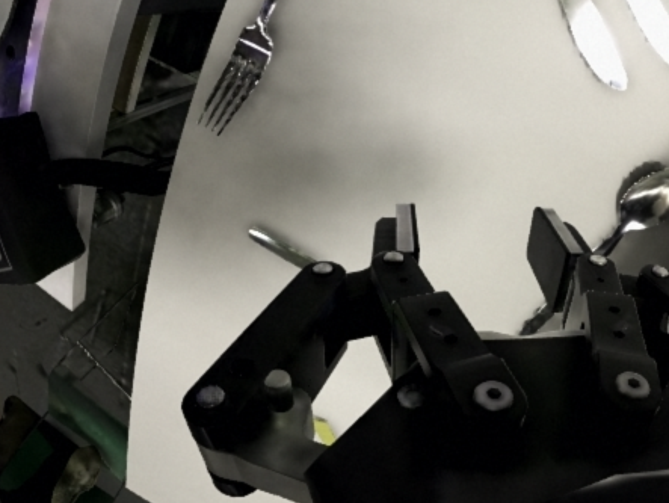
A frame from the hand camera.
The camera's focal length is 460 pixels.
Along the viewing direction, how far away is the silver knife at (x=663, y=32) in mm?
195

Tell me the distance from the viewpoint to the silver fork at (x=255, y=41). (in mm)
266

Give me the depth of point (x=582, y=308). (in mm)
96

Measure how far the silver knife at (x=663, y=32) and the spoon at (x=638, y=213) are from each other. (in mm)
120

